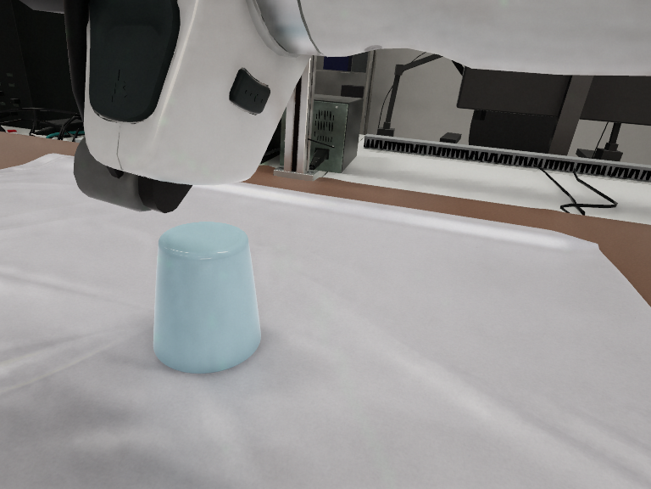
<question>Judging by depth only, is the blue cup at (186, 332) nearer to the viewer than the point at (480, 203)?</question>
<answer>yes</answer>
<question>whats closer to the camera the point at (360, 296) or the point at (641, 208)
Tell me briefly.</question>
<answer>The point at (360, 296), I think.</answer>
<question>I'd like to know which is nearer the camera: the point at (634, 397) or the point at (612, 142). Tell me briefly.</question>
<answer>Going with the point at (634, 397).</answer>
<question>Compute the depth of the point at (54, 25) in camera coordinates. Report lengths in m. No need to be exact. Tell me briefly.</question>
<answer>Close to 1.03 metres.</answer>
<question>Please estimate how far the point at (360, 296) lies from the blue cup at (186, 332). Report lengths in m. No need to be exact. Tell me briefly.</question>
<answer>Straight line: 0.17 metres.</answer>
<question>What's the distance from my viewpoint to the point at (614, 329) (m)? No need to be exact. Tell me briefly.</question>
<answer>It's roughly 0.35 metres from the lens.</answer>
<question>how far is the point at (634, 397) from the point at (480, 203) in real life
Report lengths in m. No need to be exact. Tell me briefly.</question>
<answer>Roughly 0.46 metres in a straight line.</answer>
